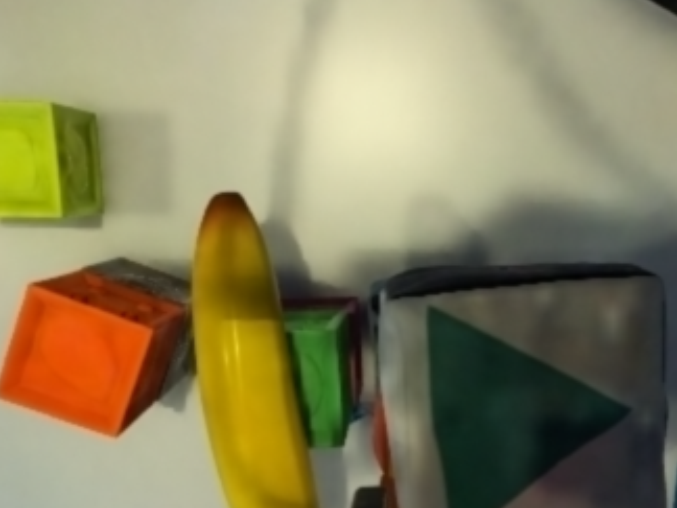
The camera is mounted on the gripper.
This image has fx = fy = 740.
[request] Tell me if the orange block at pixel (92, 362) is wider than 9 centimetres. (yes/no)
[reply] no
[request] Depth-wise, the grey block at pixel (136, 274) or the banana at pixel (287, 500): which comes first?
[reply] the banana
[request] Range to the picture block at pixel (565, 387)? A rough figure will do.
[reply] 20 centimetres
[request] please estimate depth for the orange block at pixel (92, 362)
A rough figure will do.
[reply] 32 centimetres
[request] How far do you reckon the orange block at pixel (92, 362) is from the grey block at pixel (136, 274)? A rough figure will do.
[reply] 10 centimetres
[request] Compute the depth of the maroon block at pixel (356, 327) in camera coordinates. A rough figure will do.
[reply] 43 centimetres
